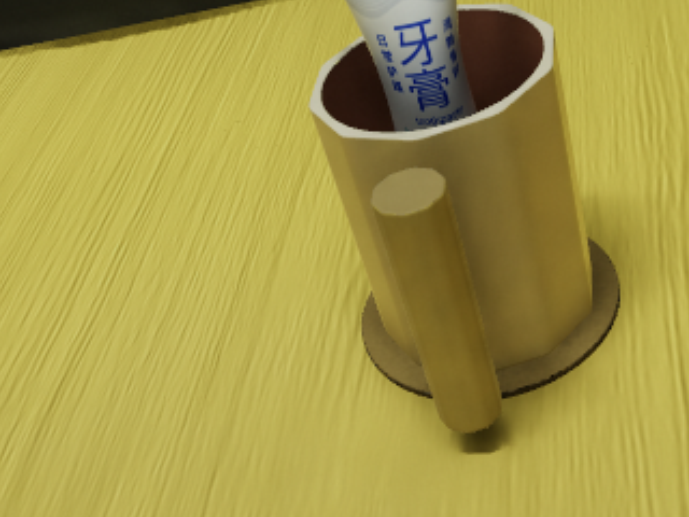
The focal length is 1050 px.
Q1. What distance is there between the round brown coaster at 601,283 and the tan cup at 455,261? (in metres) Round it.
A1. 0.11 m

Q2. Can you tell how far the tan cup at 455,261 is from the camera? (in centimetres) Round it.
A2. 30 cm

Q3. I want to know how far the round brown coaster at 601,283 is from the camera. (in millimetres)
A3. 395 mm

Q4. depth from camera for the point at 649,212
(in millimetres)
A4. 424 mm

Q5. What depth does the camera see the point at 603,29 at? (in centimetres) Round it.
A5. 54 cm

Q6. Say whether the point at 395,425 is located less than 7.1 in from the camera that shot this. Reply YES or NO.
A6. NO

